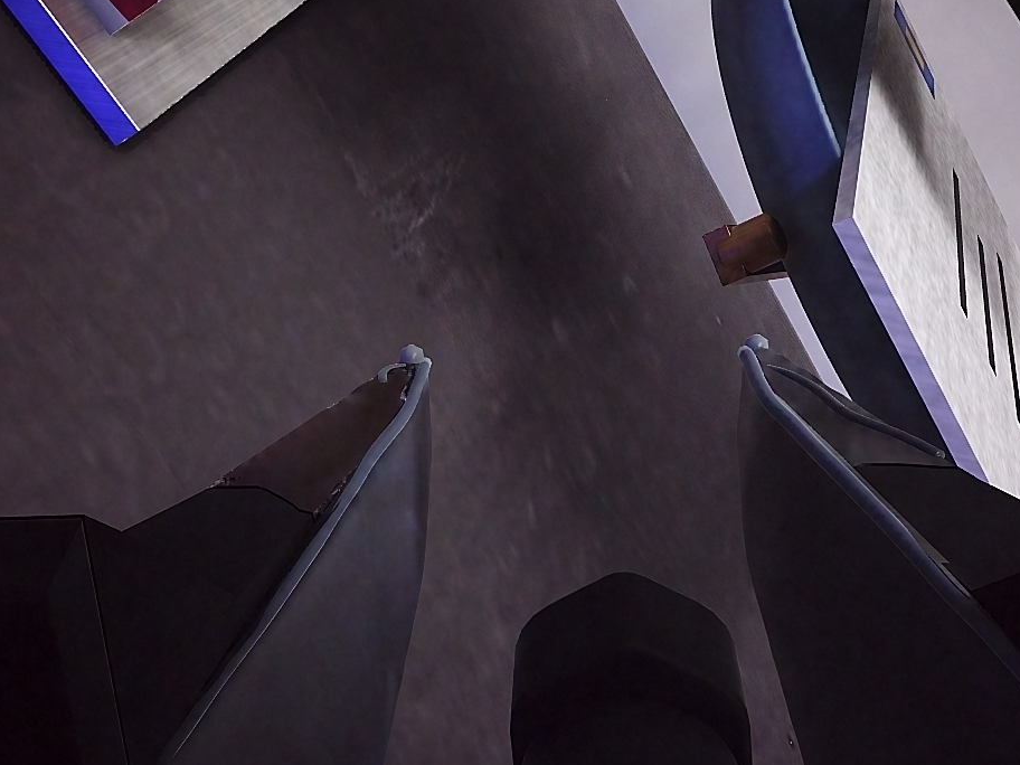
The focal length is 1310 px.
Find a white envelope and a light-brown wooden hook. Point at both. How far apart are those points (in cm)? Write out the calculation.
White envelope: pixel (952, 340), depth ≈ 26.7 cm
Light-brown wooden hook: pixel (734, 247), depth ≈ 27.7 cm
Gap in the image plane ≈ 4.8 cm
Depth gap = 27.7 − 26.7 = 1.0 cm
Straight-line distance = √(gap in the image plane² + depth gap²) = √(4.8² + 1.0²) = 4.9 cm
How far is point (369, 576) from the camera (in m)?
0.102
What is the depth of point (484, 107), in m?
0.481
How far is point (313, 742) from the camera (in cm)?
9.0
